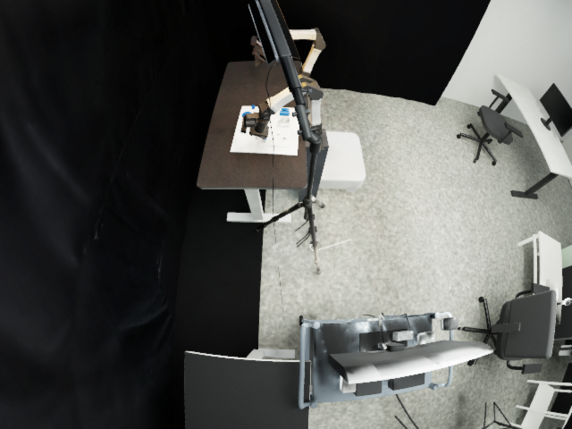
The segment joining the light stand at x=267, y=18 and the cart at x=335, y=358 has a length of 1.31 m.
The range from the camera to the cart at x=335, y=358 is 0.82 m.
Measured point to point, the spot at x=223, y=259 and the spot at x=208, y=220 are 0.36 m apart.
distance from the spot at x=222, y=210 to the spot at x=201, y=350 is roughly 1.15 m
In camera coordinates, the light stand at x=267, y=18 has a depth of 0.74 m.
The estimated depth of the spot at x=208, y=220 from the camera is 2.01 m.
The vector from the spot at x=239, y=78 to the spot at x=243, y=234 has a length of 1.22 m.
